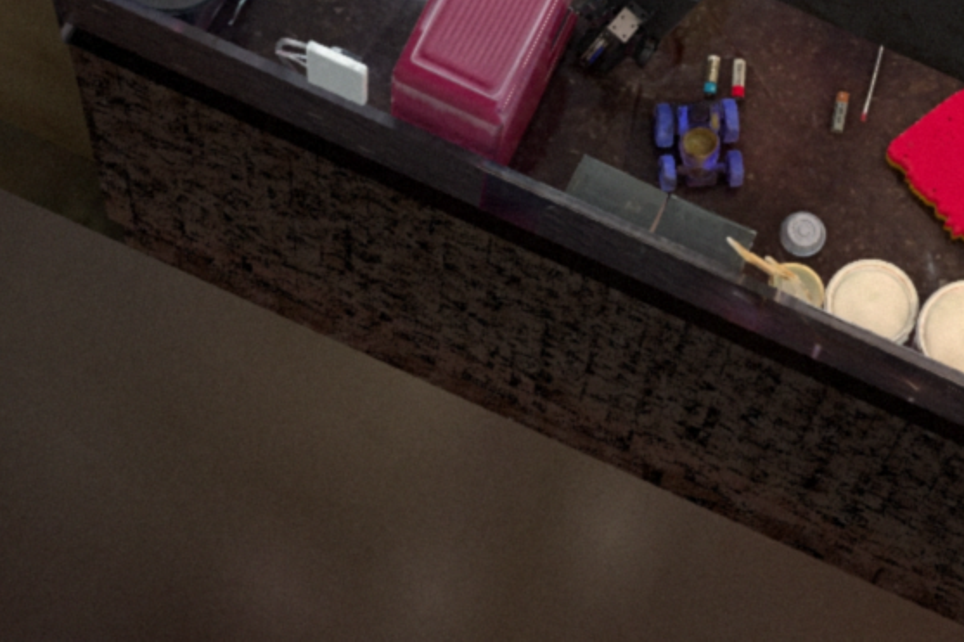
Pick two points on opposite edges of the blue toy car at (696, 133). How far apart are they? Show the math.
Real span ~ 10.2 cm
Opposite edges: (695, 100), (700, 184)
Span in the image = sqrt((700 - 695)**2 + (184 - 100)**2) = 84 px
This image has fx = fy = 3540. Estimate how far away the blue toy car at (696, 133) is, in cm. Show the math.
Depth = focal length * real span / span in the image = 3540 * 10.2 / 84 = 429.9 cm
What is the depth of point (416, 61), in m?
3.98
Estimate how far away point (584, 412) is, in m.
4.84
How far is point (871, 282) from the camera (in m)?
4.16
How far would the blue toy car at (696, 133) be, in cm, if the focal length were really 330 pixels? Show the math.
Depth = focal length * real span / span in the image = 330 * 10.2 / 84 = 40.1 cm
